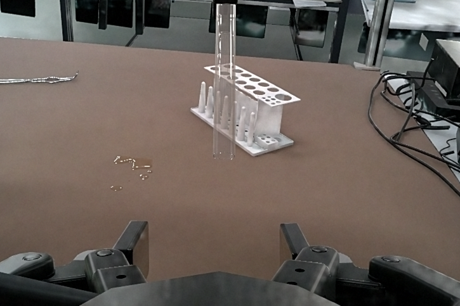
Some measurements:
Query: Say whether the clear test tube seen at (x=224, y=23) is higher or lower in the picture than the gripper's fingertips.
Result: higher
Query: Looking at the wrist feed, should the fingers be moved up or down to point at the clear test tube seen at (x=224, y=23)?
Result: up
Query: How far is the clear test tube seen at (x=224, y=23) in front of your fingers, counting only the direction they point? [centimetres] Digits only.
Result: 23.7
